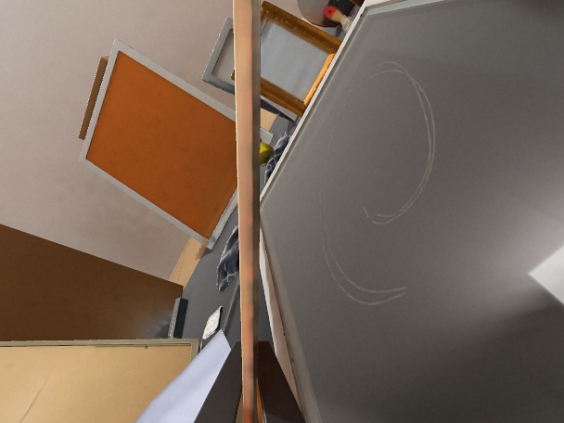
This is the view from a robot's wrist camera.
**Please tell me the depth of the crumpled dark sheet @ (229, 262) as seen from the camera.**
around 0.761 meters

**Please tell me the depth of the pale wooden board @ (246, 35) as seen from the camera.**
around 0.058 meters

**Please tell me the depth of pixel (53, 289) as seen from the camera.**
around 0.973 meters

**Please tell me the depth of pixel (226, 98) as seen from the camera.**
around 1.342 meters

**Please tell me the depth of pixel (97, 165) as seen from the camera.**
around 1.063 meters

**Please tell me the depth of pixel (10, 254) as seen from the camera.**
around 0.995 meters

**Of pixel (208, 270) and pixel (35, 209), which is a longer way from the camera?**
pixel (35, 209)

